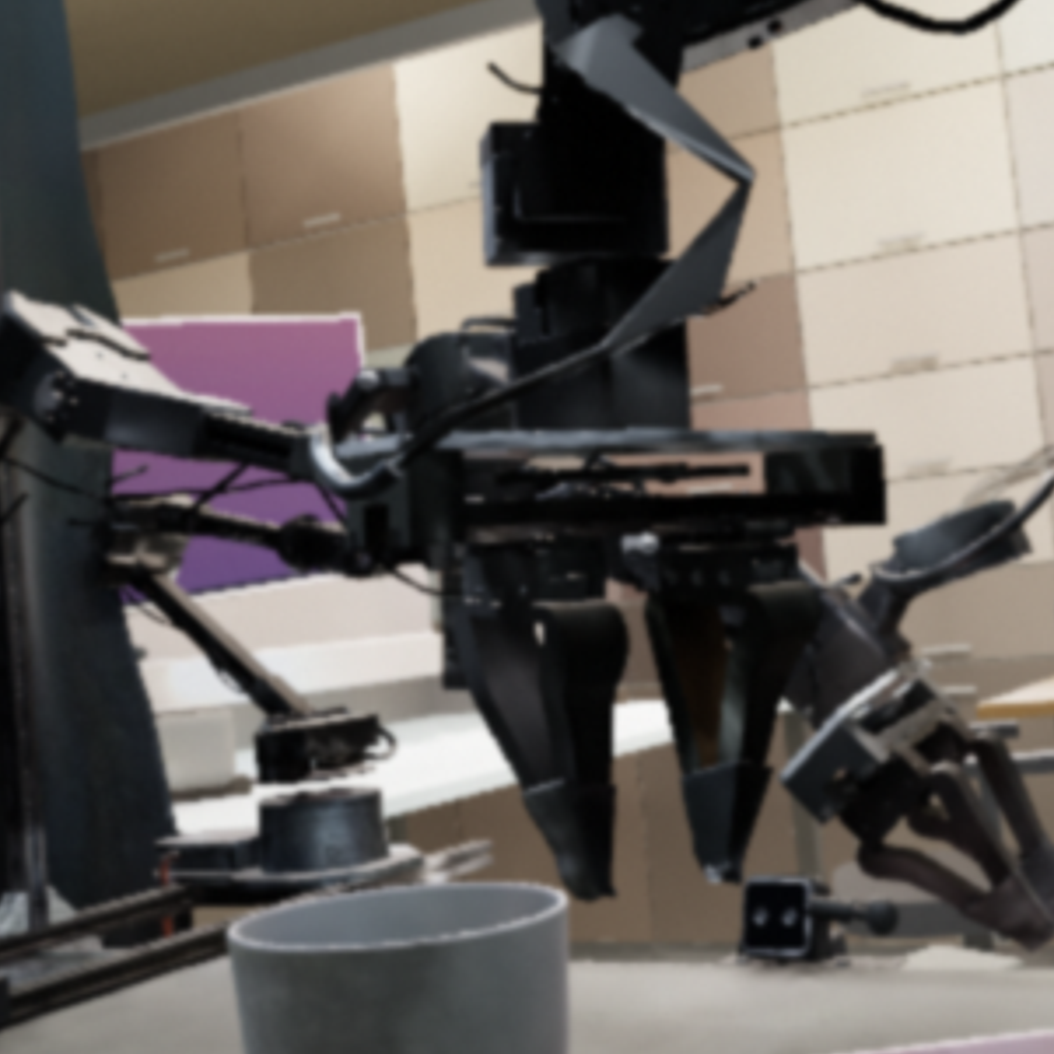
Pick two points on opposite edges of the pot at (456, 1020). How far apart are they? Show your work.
Real size ≈ 11.4 cm
Edge pixels: (241, 1029), (569, 1029)
Apparent size = 569 - 241 = 328 px
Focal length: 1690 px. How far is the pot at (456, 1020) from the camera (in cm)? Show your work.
Distance from the camera = focal length * real size / apparent size = 1690 * 11.4 / 328 = 58.7 cm
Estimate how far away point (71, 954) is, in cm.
122.7
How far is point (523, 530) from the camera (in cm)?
41.2
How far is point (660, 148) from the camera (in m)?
0.435
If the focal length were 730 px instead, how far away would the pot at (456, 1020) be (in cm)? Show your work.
Distance from the camera = focal length * real size / apparent size = 730 * 11.4 / 328 = 25.4 cm
